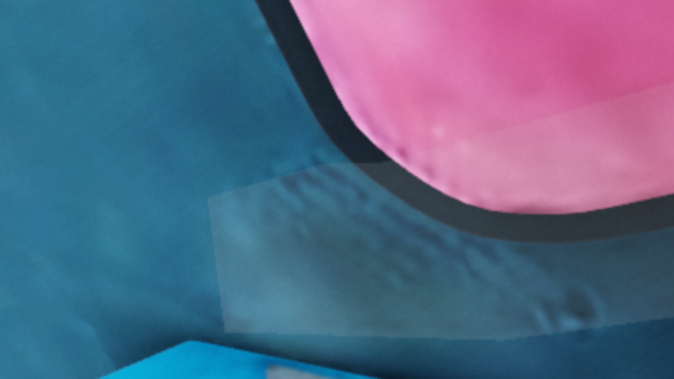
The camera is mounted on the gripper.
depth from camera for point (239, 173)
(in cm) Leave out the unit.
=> 19.2
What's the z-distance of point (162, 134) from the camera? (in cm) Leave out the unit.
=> 19.5
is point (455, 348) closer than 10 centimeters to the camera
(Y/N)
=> N
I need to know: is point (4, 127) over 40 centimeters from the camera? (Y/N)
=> N
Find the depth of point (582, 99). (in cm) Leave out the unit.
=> 15.3
